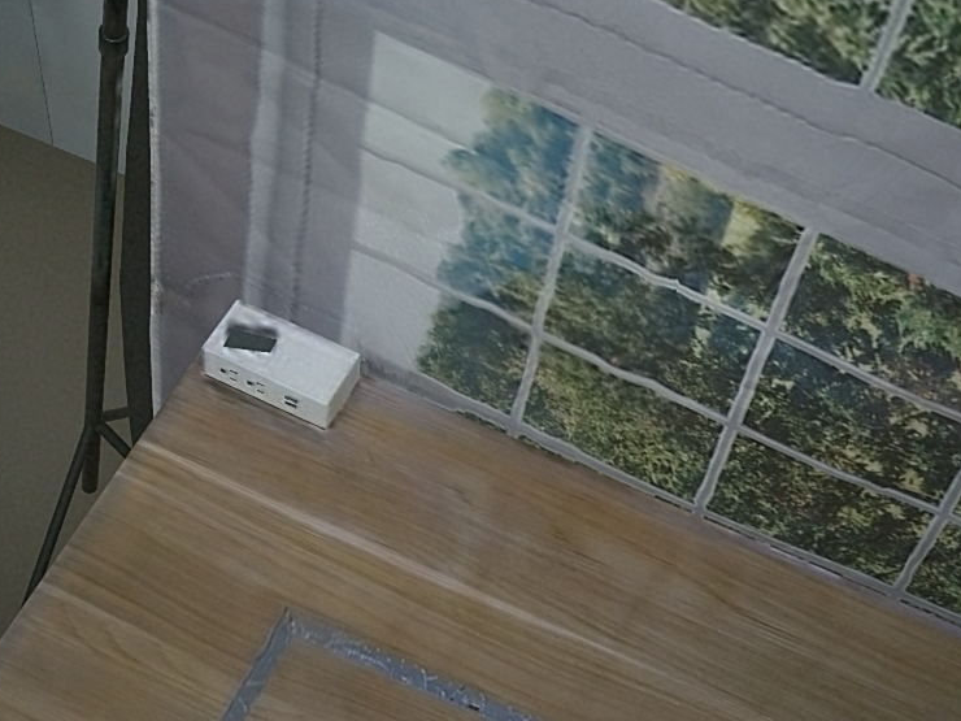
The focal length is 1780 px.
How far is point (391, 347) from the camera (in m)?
1.769
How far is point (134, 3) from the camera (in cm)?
265.3
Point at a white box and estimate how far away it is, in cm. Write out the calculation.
Pixel: (317, 391)
Endpoints: (213, 332), (348, 394)
Span in pixels = sqrt((348 - 213)^2 + (394 - 332)^2) = 149 px
Physical span: about 14.5 cm
Depth = focal length * physical span / span in pixels = 1780 * 14.5 / 149 = 173.2 cm
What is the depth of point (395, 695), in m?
1.585
